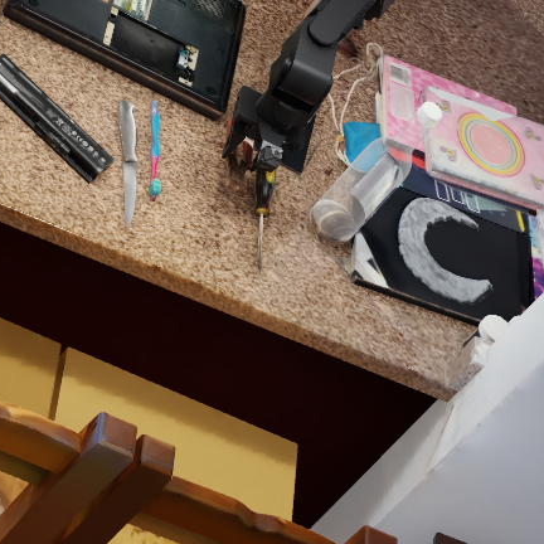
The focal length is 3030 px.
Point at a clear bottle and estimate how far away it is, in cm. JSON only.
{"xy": [336, 224], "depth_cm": 422.4}
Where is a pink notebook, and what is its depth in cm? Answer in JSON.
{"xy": [486, 132], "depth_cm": 451.5}
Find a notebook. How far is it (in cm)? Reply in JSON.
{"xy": [441, 192], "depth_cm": 442.0}
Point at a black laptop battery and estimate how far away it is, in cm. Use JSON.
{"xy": [19, 83], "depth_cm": 408.3}
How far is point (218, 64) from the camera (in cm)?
429.9
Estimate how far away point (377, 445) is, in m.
4.658
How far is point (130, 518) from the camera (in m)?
3.786
